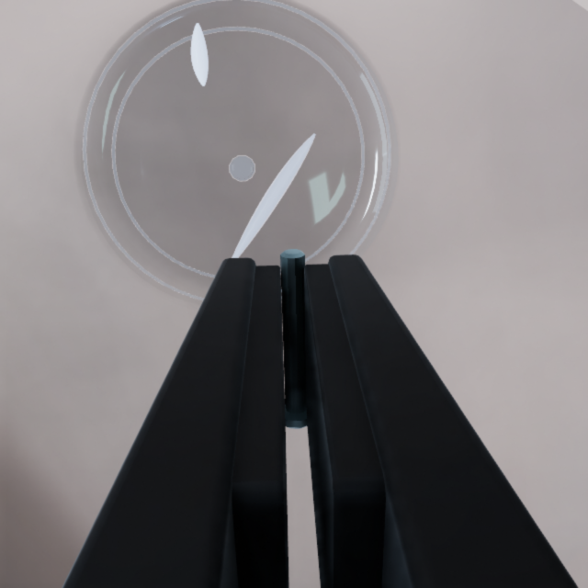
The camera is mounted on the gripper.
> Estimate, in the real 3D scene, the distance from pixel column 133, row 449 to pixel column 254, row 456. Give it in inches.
0.3
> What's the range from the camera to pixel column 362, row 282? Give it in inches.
2.4
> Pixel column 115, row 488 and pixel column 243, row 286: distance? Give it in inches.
1.2
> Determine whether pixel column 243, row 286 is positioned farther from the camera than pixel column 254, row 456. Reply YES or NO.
YES.
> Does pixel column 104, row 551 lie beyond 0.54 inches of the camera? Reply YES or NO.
YES.
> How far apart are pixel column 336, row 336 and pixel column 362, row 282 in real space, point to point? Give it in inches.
0.5
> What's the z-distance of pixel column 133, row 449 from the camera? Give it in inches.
1.4
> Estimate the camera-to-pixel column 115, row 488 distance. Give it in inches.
1.3
